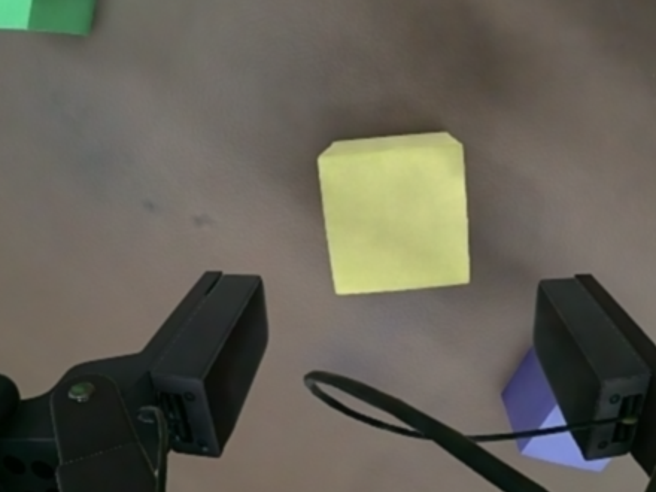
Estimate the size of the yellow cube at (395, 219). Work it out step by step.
Physical size ≈ 7.0 cm
Endpoints: (388, 137), (402, 290)
Apparent size = sqrt((402 - 388)^2 + (290 - 137)^2) = 154 px
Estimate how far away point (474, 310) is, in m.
0.28
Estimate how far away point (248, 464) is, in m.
0.31
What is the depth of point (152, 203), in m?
0.26
